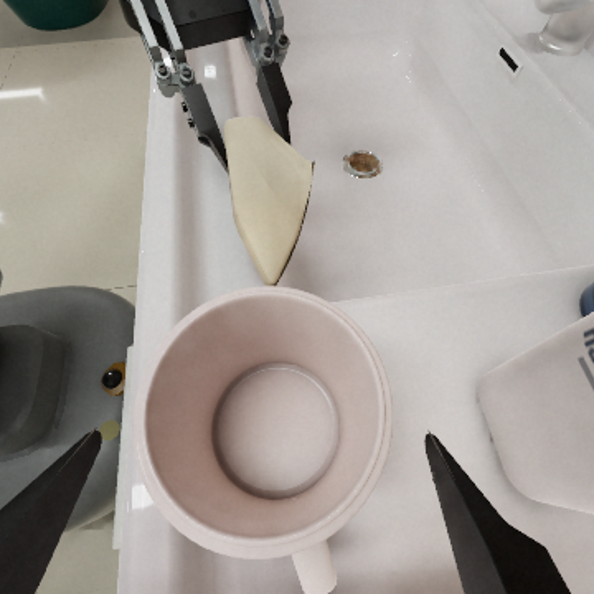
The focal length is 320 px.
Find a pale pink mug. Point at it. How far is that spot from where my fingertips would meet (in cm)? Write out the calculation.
Where the fingertips would meet: pixel (264, 405), depth: about 11.4 cm
Pale pink mug: pixel (269, 373), depth: about 19.2 cm
Ahead = object depth - fingertip depth = 19.2 - 11.4 = 7.8 cm
Right of the fingertips: about -0.5 cm
Down from the fingertips: about 0.8 cm
Straight-line distance = sqrt(ahead^2 + right^2 + down^2) = sqrt(7.8^2 + (-0.5)^2 + 0.8^2) = 7.9 cm
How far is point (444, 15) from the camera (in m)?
0.486
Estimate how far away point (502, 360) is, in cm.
20.4
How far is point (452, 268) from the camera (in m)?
0.400
